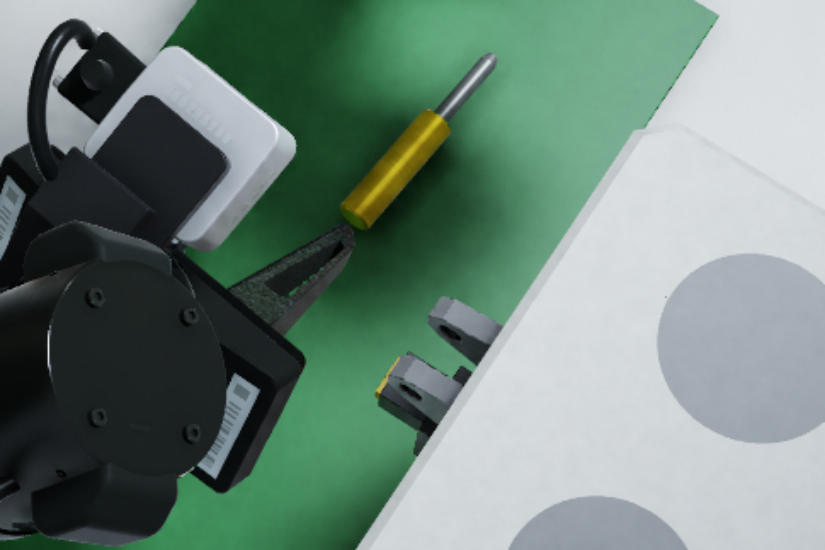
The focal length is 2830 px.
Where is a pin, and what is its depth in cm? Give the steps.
Position in the image: (419, 131)
Edges: (350, 221), (494, 55)
Size in pixels = √((494 − 350)² + (221 − 55)²) = 220 px
True size ≈ 7.6 cm
Depth = focal length × true size ÷ size in pixels = 2830 × 7.6 ÷ 220 = 97.8 cm
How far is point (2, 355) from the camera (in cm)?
68.3
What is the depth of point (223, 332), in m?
0.793
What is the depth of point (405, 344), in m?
0.917
